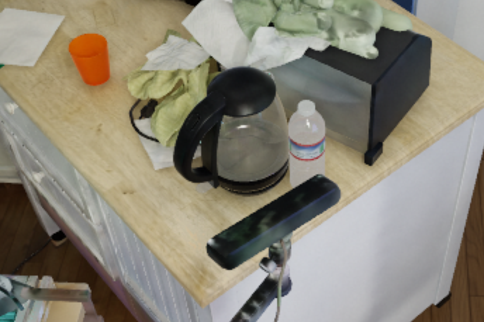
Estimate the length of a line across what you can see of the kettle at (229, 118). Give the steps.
Physical size ≈ 21.5 cm
Endpoints: (228, 69), (232, 189)
Size in the image = sqrt((232 - 228)^2 + (189 - 69)^2) = 120 px
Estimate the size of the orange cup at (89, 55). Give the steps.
Physical size ≈ 10.3 cm
Endpoints: (89, 34), (89, 85)
Size in the image = 85 - 34 = 51 px
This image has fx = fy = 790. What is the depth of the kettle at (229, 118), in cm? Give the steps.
Depth = focal length * physical size / size in the image = 790 * 21.5 / 120 = 141.5 cm
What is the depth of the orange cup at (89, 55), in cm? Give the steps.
Depth = focal length * physical size / size in the image = 790 * 10.3 / 51 = 159.5 cm
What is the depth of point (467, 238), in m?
2.485
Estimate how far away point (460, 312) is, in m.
2.314
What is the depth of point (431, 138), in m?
1.542
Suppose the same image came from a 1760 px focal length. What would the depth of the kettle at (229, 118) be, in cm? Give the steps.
Depth = focal length * physical size / size in the image = 1760 * 21.5 / 120 = 315.3 cm
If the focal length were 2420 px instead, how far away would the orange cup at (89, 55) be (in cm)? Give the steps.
Depth = focal length * physical size / size in the image = 2420 * 10.3 / 51 = 488.7 cm
